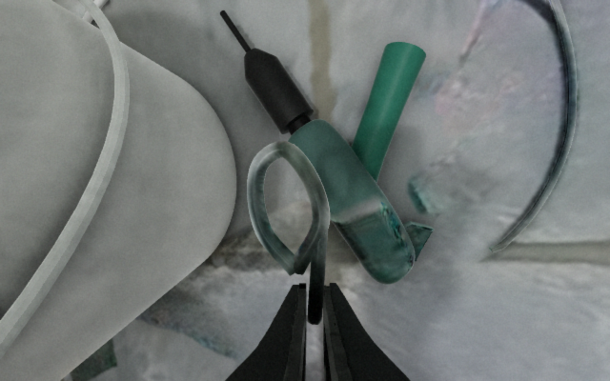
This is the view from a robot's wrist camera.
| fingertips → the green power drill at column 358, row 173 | 0.137 meters |
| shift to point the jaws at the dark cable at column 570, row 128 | right: 0.231 meters, up: 0.037 meters |
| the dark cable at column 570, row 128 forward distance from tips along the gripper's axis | 0.163 meters |
